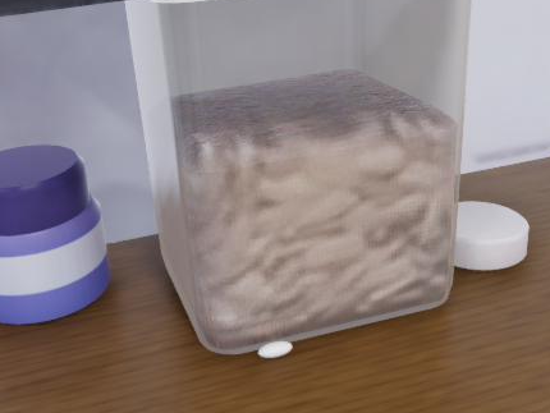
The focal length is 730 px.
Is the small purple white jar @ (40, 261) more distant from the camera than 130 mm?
yes

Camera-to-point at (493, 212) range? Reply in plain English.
Maybe 306 mm.

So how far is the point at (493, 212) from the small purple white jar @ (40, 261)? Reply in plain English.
About 180 mm apart.

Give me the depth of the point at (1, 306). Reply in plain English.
That's 263 mm.

